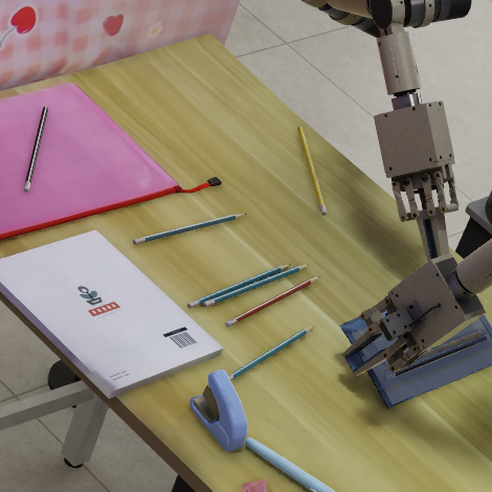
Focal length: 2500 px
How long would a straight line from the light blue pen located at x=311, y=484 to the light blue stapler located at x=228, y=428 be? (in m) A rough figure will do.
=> About 0.1 m apart.
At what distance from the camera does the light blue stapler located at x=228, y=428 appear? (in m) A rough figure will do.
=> Close to 2.9 m.
